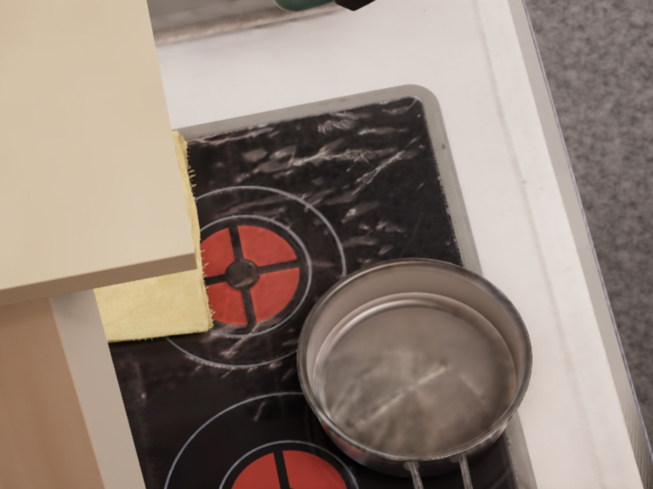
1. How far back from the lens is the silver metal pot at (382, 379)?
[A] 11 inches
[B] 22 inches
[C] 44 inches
[C] 44 inches
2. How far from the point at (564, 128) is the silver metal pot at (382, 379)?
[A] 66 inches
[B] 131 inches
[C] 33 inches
[C] 33 inches
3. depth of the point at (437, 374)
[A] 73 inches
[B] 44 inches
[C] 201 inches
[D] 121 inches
[B] 44 inches
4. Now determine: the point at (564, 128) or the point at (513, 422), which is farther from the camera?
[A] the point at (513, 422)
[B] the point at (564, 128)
[B] the point at (564, 128)
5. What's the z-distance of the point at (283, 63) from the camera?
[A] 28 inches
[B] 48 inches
[B] 48 inches
